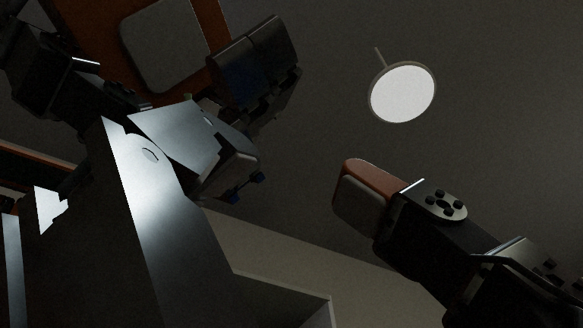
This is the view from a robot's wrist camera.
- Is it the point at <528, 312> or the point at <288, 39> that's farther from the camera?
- the point at <288, 39>
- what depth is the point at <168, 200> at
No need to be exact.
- 9 centimeters
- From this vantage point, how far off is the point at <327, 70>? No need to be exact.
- 162 centimeters
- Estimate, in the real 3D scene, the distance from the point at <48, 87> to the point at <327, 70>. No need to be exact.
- 145 centimeters
